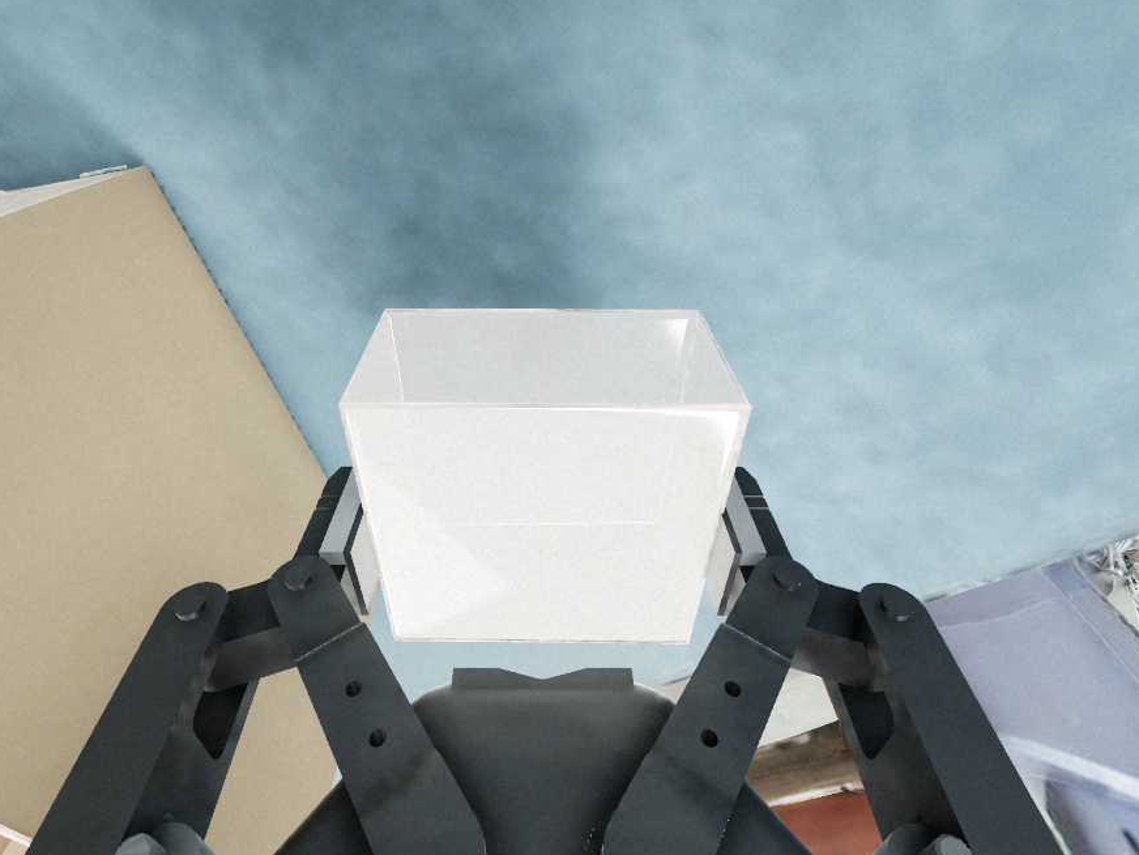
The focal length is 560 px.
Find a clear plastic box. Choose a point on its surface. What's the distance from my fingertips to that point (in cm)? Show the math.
Where the fingertips would meet: at (541, 462), depth ~ 15.7 cm
Clear plastic box: at (473, 483), depth ~ 12.2 cm
Forward = object depth - fingertip depth = 12.2 - 15.7 = -3.5 cm
Right of the fingertips ~ -1.5 cm
Down from the fingertips ~ 0.0 cm
Total distance = sqrt(forward**2 + right**2 + down**2) = sqrt((-3.5)**2 + (-1.5)**2 + 0.0**2) = 3.8 cm
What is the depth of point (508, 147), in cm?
18.5
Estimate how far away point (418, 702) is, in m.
0.09
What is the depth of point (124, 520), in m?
0.16
